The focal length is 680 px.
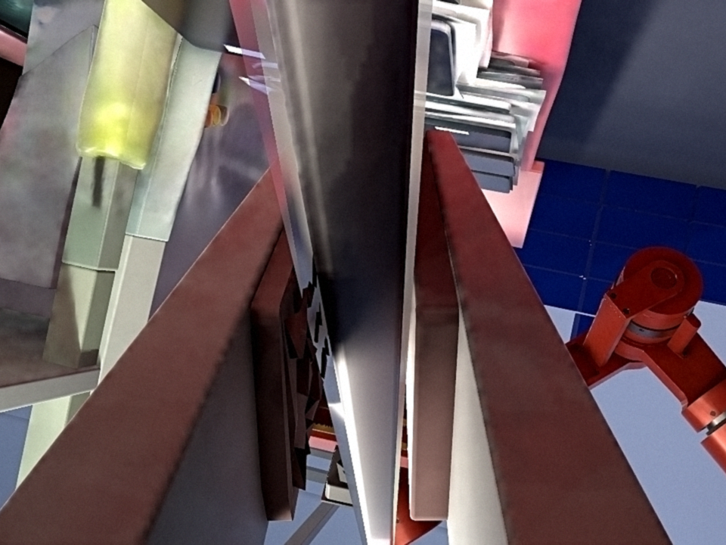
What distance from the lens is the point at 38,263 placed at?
2.474 feet

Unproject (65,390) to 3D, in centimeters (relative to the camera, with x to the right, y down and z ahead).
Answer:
(-28.4, 11.3, 67.4)

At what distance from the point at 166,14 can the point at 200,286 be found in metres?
0.66

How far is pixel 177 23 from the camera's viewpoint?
656mm

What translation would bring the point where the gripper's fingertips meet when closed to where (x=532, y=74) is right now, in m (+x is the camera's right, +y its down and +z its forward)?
(0.175, -0.196, 0.599)

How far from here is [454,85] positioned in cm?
65.7

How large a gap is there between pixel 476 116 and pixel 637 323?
11.08 inches

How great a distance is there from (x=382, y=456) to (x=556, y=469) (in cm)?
7.9

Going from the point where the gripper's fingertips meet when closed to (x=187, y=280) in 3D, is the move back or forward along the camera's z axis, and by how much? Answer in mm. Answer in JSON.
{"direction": "back", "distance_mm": 50}

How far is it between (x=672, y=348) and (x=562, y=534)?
0.59 meters

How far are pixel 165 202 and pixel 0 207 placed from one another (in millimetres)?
184

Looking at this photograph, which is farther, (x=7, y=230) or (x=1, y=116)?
(x=1, y=116)

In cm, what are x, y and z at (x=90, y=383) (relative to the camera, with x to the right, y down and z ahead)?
(-27.6, 11.2, 71.2)

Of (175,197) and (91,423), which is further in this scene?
(175,197)

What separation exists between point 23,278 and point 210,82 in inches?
11.44

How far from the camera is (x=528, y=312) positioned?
4.5 centimetres

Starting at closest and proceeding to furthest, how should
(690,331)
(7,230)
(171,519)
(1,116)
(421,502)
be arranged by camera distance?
1. (171,519)
2. (421,502)
3. (690,331)
4. (7,230)
5. (1,116)

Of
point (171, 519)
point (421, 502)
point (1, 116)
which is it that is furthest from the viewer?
point (1, 116)

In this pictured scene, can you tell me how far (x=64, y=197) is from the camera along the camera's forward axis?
0.75 metres

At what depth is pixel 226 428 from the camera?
0.134 feet

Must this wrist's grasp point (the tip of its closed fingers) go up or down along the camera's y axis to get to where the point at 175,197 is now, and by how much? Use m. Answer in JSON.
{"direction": "up", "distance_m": 0.069}

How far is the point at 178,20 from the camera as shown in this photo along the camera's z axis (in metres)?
0.65

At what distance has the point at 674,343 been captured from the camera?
0.55 metres

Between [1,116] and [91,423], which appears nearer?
[91,423]

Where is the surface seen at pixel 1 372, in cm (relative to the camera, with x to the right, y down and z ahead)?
(-32.1, 8.9, 63.0)

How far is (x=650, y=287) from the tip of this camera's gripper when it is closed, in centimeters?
48.2

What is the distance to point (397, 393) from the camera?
0.08m
